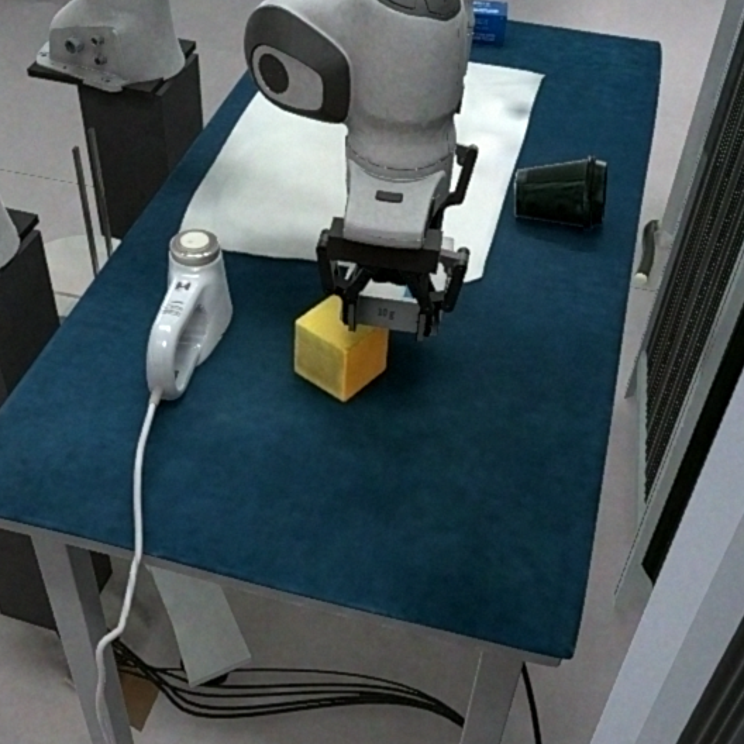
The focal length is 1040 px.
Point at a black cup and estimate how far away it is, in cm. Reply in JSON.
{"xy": [558, 193], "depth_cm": 126.9}
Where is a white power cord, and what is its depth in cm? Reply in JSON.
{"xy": [138, 468], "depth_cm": 98.7}
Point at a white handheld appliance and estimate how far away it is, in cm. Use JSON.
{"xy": [199, 320], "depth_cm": 112.4}
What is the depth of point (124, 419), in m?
1.073
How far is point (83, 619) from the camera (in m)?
1.175
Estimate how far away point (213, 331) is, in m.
1.138
